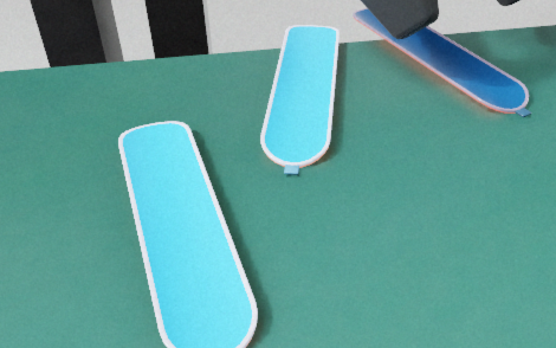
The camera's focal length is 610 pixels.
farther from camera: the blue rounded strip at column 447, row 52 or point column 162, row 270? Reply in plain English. In terms of distance to the camera, between the blue rounded strip at column 447, row 52 and point column 162, row 270 the larger belongs to the blue rounded strip at column 447, row 52.
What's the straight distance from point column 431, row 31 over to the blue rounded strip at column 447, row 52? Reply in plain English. Going straight from point column 431, row 31 to the blue rounded strip at column 447, row 52 covers 0.011 m.
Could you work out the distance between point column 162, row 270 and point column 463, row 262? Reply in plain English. Measured point to point, point column 162, row 270 and point column 463, row 262 are 0.050 m apart.
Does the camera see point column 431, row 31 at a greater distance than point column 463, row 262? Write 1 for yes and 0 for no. 1
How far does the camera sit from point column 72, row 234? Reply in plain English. Point column 72, row 234 appears at a camera distance of 0.110 m.
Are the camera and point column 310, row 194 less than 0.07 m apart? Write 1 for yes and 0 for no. 0
